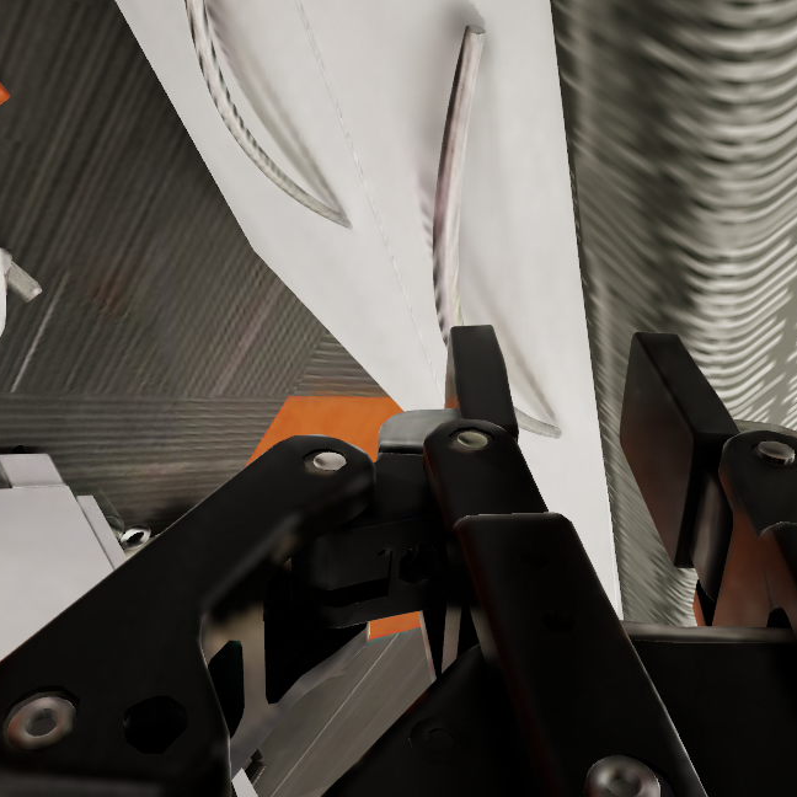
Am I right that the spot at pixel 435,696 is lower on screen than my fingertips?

Yes.

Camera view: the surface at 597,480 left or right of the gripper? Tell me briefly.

My answer: right.

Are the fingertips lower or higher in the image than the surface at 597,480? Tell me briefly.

The fingertips are higher in the image.

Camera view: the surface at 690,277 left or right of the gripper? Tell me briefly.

My answer: right.

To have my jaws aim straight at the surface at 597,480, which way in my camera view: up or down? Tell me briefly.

Go down.

